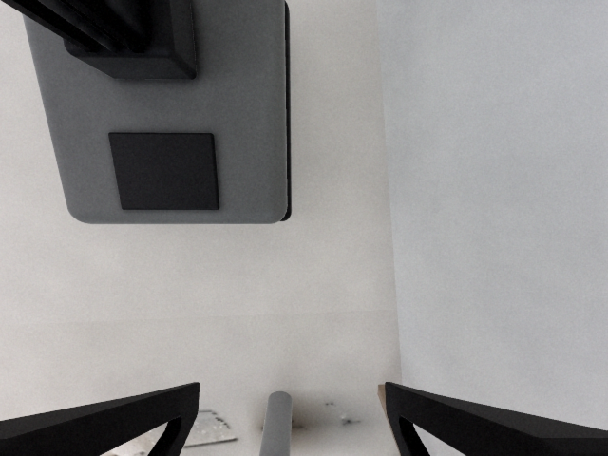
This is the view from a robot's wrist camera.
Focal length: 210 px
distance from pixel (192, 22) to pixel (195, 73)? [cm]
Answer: ~8.5 cm.
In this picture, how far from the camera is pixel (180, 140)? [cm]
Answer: ~41.0 cm.
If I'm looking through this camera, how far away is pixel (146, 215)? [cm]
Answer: ~45.0 cm.
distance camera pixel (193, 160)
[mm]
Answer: ~418 mm.
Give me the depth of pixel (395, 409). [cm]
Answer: ~9.1 cm.
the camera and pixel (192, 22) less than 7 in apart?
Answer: No.
